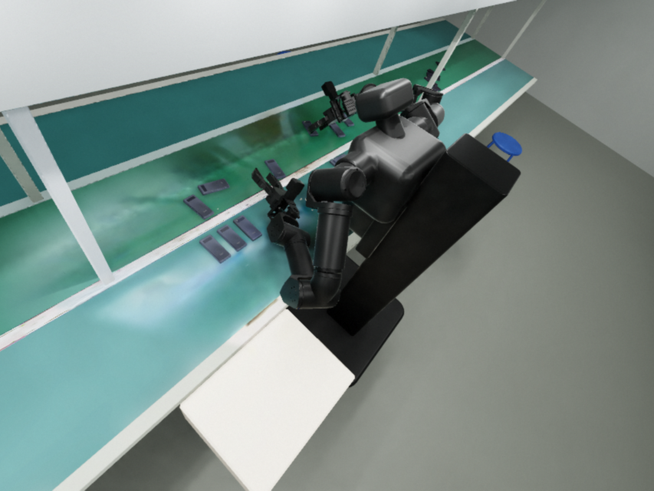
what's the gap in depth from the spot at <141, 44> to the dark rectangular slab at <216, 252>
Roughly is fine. About 63cm.
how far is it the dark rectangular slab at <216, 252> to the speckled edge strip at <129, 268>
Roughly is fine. approx 26cm
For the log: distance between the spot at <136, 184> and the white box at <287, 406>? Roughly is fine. Looks like 94cm.
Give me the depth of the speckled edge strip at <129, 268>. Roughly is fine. It's 98cm away.
